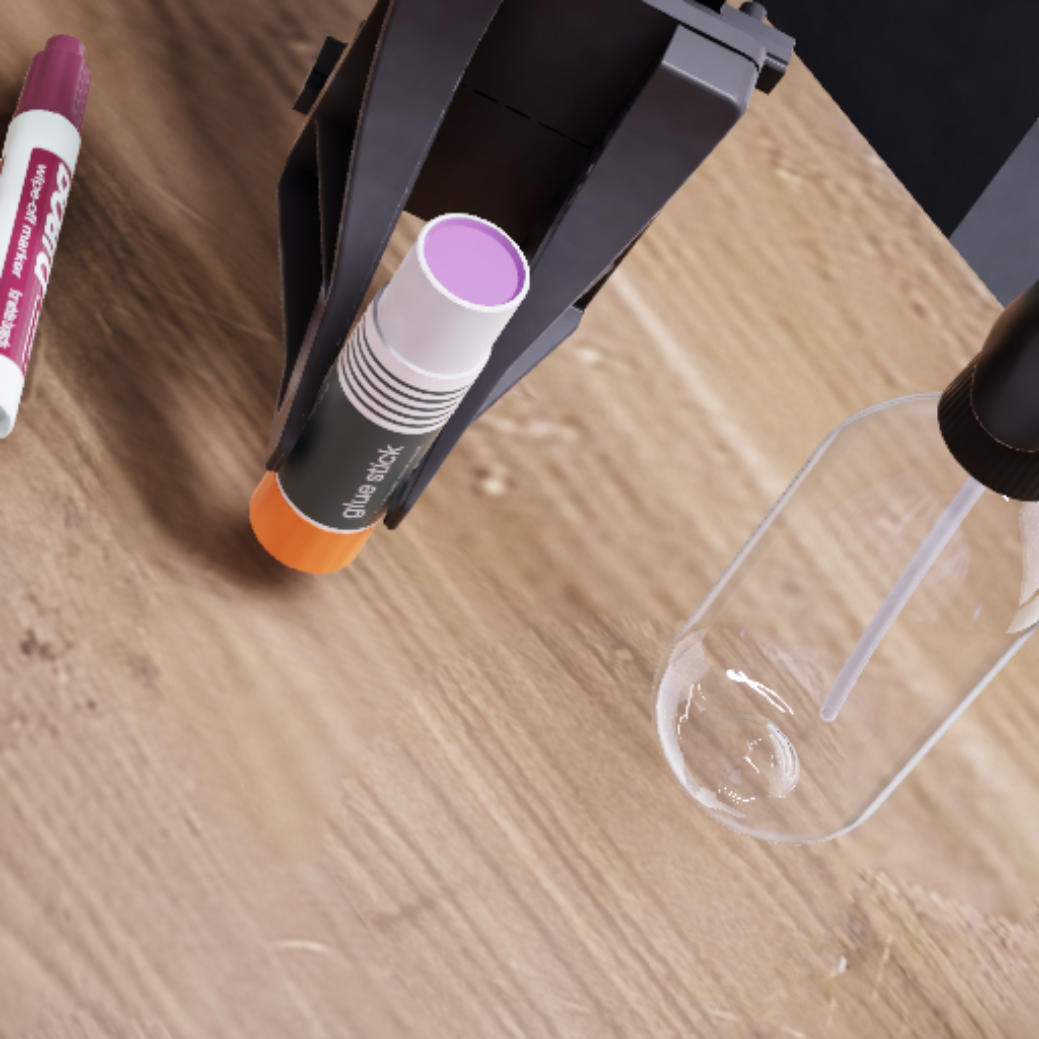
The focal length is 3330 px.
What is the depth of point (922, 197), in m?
1.189
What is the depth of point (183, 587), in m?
0.743
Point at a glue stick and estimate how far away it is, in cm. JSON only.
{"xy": [410, 368], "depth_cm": 68.1}
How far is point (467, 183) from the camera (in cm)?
75.0
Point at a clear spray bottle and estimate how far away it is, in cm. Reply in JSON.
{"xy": [826, 599], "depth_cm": 69.7}
